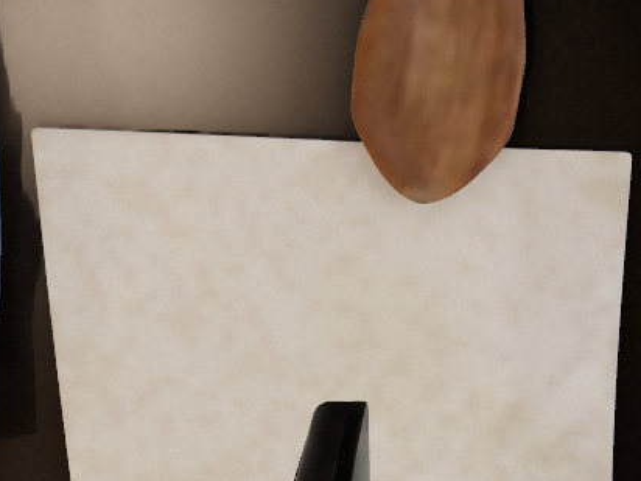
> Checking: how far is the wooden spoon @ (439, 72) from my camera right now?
Approximately 33.5 centimetres
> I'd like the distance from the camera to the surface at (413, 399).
Approximately 36.9 centimetres
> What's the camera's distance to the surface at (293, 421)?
Approximately 37.6 centimetres
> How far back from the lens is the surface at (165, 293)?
Approximately 36.7 centimetres
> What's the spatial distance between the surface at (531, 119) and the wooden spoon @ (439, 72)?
Approximately 3.0 centimetres
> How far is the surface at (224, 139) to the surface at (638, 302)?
Approximately 12.9 centimetres
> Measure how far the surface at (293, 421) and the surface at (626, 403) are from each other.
Approximately 10.1 centimetres
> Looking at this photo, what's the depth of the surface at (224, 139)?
Approximately 35.0 centimetres
